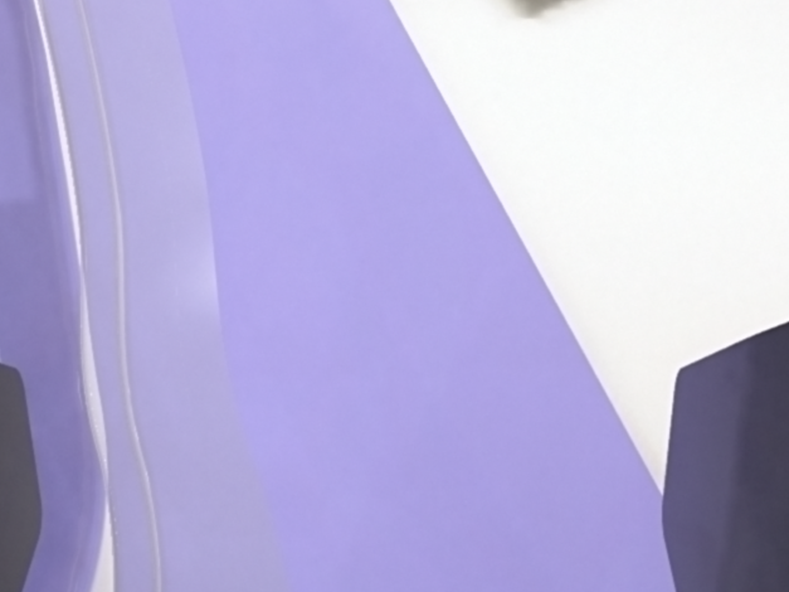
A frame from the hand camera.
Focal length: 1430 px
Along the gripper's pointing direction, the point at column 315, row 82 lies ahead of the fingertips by 0.10 m.
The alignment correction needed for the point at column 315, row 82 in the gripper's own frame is 0.01 m left and 0.03 m down.
